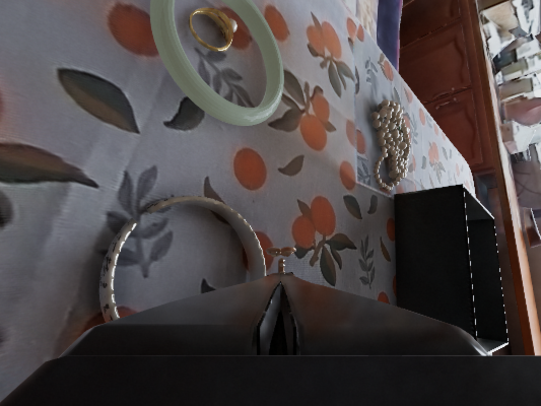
[request] Please estimate how far the green jade bangle at (x=208, y=104) lies from the spot at pixel (x=249, y=270). Use centimetres. Answer in a sentence.
[reply] The green jade bangle at (x=208, y=104) and the spot at pixel (x=249, y=270) are 7.8 cm apart.
[request] hey which is further back, the green jade bangle at (x=208, y=104) or the spot at pixel (x=428, y=83)
Answer in a sentence.
[reply] Measured from the camera, the farther of the green jade bangle at (x=208, y=104) and the spot at pixel (x=428, y=83) is the spot at pixel (x=428, y=83).
[request] Relative to the camera, is the spot at pixel (x=414, y=197) nearer than the cabinet at (x=482, y=72)? Yes or no?
[reply] yes
[request] Checking: how far is the spot at pixel (x=106, y=286) from my camera right now in centimetres? Answer in a sentence.
[reply] The spot at pixel (x=106, y=286) lies at roughly 9.3 cm from the camera.
[request] Please determine how far apart the bottles at (x=520, y=68) and the spot at pixel (x=414, y=197) are. Use centimetres. Answer in a sentence.
[reply] The real-world distance between the bottles at (x=520, y=68) and the spot at pixel (x=414, y=197) is approximately 175.1 cm.
[request] Estimate depth: the bottles at (x=520, y=68). Use centimetres. Answer in a sentence.
[reply] The camera sees the bottles at (x=520, y=68) at a depth of 140.8 cm.
[request] From the cabinet at (x=482, y=72), how far is the spot at pixel (x=106, y=286) in centimetres? Answer in a sentence.
[reply] As the crow flies, the cabinet at (x=482, y=72) to the spot at pixel (x=106, y=286) is 178.5 cm.
[request] closest to cam between the spot at pixel (x=468, y=148) and the spot at pixel (x=249, y=270)? Answer in a sentence.
[reply] Of the spot at pixel (x=468, y=148) and the spot at pixel (x=249, y=270), the shallower in depth is the spot at pixel (x=249, y=270).
